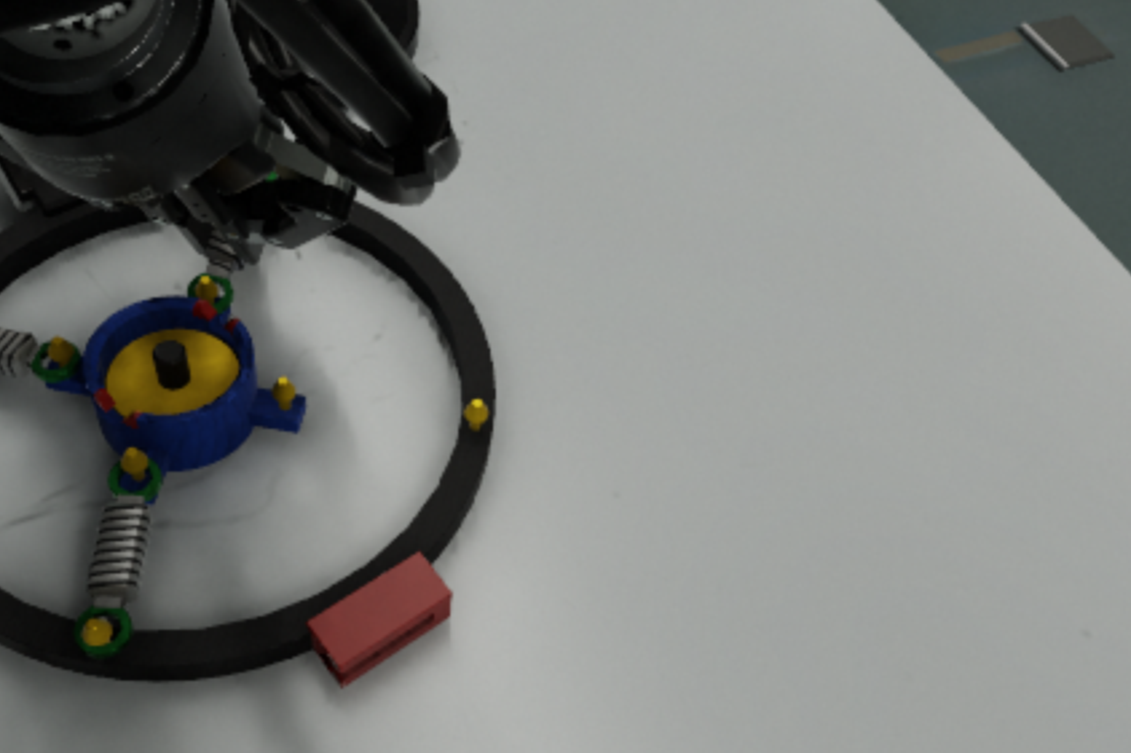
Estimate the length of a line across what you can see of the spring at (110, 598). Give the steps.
Physical span ≈ 6.0 cm
Edge pixels: (97, 659), (135, 490)
Span in pixels = √((135 − 97)² + (659 − 490)²) = 173 px
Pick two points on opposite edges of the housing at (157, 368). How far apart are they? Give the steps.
Physical span ≈ 6.8 cm
Edge pixels: (115, 313), (225, 457)
Span in pixels = √((225 − 115)² + (457 − 313)²) = 181 px
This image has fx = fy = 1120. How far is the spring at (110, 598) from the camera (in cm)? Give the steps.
Depth = focal length × physical span ÷ span in pixels = 1120 × 6.0 ÷ 173 = 38.8 cm
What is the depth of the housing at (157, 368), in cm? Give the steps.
Depth = focal length × physical span ÷ span in pixels = 1120 × 6.8 ÷ 181 = 42.1 cm
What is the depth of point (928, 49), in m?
1.865
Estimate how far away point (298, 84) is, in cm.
25.6
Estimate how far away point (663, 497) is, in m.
0.444
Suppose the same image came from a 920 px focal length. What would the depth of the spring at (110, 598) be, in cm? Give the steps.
Depth = focal length × physical span ÷ span in pixels = 920 × 6.0 ÷ 173 = 31.9 cm
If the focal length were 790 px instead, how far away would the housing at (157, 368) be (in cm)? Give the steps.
Depth = focal length × physical span ÷ span in pixels = 790 × 6.8 ÷ 181 = 29.7 cm
